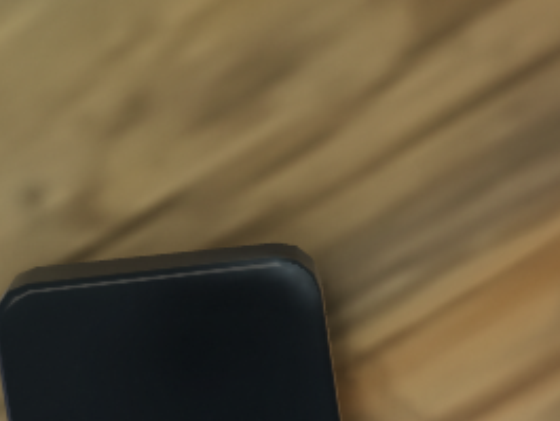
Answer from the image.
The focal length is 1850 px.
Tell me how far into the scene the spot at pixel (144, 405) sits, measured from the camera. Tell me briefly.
The spot at pixel (144, 405) has a depth from the camera of 25.8 cm.
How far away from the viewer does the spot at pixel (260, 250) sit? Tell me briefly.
The spot at pixel (260, 250) appears at a camera distance of 26.0 cm.
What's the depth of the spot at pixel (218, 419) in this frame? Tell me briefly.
Along the camera's viewing axis, the spot at pixel (218, 419) is 25.8 cm out.
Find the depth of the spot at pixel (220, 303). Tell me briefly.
Looking through the camera, the spot at pixel (220, 303) is about 25.5 cm away.
